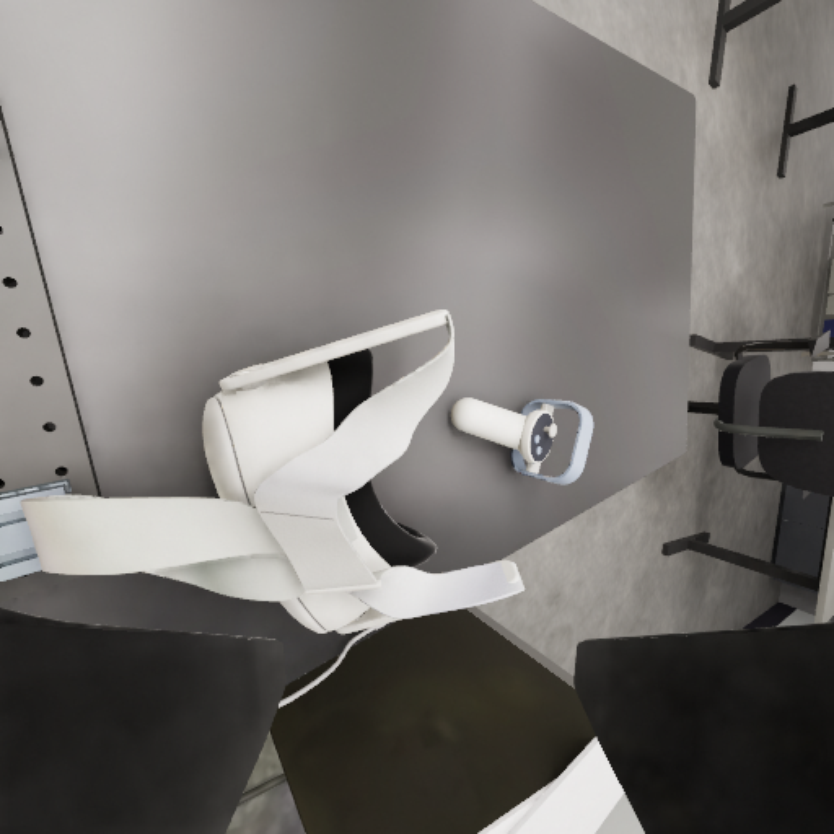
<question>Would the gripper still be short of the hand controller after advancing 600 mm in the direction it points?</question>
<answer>No.</answer>
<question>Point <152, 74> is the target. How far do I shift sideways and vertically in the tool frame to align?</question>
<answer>Left: 159 mm, up: 224 mm.</answer>
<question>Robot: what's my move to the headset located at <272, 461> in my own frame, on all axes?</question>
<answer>Left: 82 mm, up: 5 mm, forward: 130 mm.</answer>
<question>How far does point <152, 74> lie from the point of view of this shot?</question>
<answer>233 mm.</answer>
